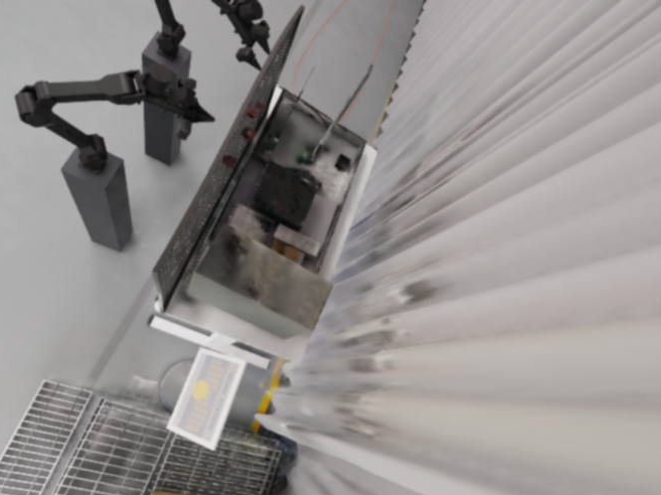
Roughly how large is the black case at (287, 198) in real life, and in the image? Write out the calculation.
True span: about 23.3 cm
Endpoints: (257, 184), (308, 209)
Apparent span = sqrt((308 - 257)^2 + (209 - 184)^2) = 57 px
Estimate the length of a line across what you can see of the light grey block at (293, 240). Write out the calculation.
True span: about 20.4 cm
Endpoints: (274, 231), (317, 251)
Apparent span = sqrt((317 - 274)^2 + (251 - 231)^2) = 47 px
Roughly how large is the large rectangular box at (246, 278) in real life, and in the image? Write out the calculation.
True span: about 41.6 cm
Endpoints: (203, 256), (319, 315)
Apparent span = sqrt((319 - 203)^2 + (315 - 256)^2) = 130 px
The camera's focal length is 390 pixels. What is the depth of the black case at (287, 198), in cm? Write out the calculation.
Distance = focal length * true span / apparent span = 390 * 23.3 / 57 = 159.4 cm
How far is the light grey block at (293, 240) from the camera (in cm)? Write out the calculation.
Distance = focal length * true span / apparent span = 390 * 20.4 / 47 = 169.3 cm
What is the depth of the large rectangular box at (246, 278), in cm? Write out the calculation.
Distance = focal length * true span / apparent span = 390 * 41.6 / 130 = 124.8 cm
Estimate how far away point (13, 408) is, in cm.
181.0
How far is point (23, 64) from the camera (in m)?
2.091
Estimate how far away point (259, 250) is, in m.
1.311
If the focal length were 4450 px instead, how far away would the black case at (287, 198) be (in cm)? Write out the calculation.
Distance = focal length * true span / apparent span = 4450 * 23.3 / 57 = 1819.0 cm
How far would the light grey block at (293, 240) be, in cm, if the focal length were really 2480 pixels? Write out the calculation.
Distance = focal length * true span / apparent span = 2480 * 20.4 / 47 = 1076.4 cm
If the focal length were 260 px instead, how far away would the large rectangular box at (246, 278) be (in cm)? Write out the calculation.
Distance = focal length * true span / apparent span = 260 * 41.6 / 130 = 83.2 cm
